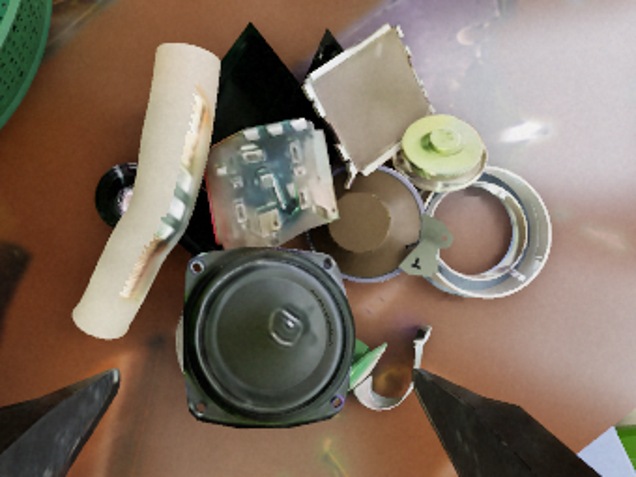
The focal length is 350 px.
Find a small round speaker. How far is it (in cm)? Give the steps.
Position in the image: (367, 236)
Opposite edges: (336, 208), (439, 259)
Size in pixels = sqrt((439 - 336)^2 + (259 - 208)^2) = 115 px
Physical size ≈ 6.1 cm
Depth = focal length * physical size / size in pixels = 350 * 6.1 / 115 = 18.6 cm
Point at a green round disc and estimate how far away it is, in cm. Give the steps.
Position in the image: (444, 154)
Opposite edges: (404, 133), (480, 175)
Size in pixels = sqrt((480 - 404)^2 + (175 - 133)^2) = 87 px
Physical size ≈ 4.8 cm
Depth = focal length * physical size / size in pixels = 350 * 4.8 / 87 = 19.3 cm
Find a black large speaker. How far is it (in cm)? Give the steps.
Position in the image: (236, 328)
Opposite edges: (269, 247), (269, 427)
Size in pixels = 427 - 247 = 180 px
Physical size ≈ 8.2 cm
Depth = focal length * physical size / size in pixels = 350 * 8.2 / 180 = 15.9 cm
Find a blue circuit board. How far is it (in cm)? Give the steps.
Position in the image: (259, 173)
Opposite edges: (207, 197), (330, 175)
Size in pixels = sqrt((330 - 207)^2 + (197 - 175)^2) = 125 px
Physical size ≈ 6.6 cm
Depth = focal length * physical size / size in pixels = 350 * 6.6 / 125 = 18.5 cm
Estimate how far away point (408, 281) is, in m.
0.222
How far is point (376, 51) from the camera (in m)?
0.203
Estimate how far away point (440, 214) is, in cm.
22.4
